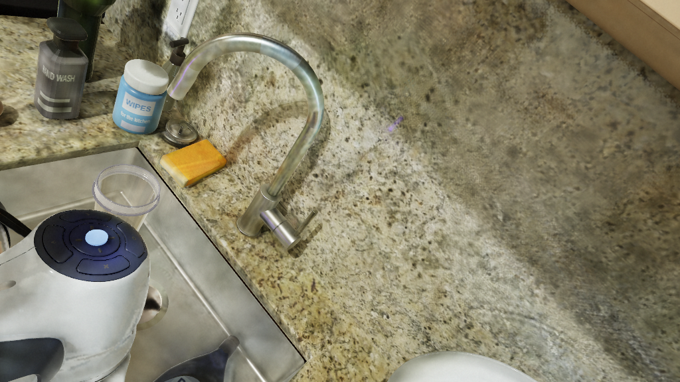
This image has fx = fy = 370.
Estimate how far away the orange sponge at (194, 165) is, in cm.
75.1
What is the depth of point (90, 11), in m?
0.641
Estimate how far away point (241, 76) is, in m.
0.704
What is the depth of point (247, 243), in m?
0.696
